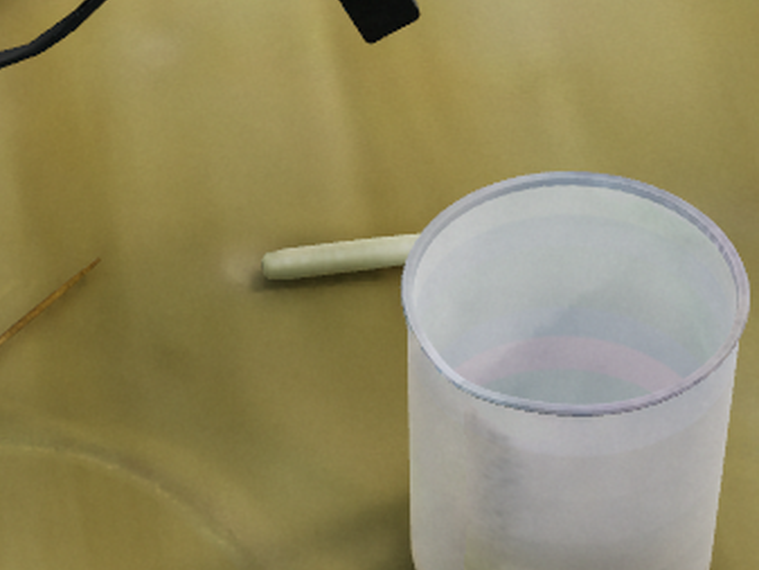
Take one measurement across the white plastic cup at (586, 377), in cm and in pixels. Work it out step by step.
True span ≈ 10.8 cm
Edges: (407, 369), (733, 385)
Span in pixels = √((733 − 407)² + (385 − 369)²) = 326 px
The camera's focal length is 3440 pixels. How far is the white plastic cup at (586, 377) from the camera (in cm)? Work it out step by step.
Distance from the camera = focal length × true span ÷ span in pixels = 3440 × 10.8 ÷ 326 = 114.0 cm
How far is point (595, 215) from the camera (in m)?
1.195
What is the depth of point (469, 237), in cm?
119.1
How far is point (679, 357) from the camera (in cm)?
121.5
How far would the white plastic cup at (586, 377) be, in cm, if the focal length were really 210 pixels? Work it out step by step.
Distance from the camera = focal length × true span ÷ span in pixels = 210 × 10.8 ÷ 326 = 7.0 cm
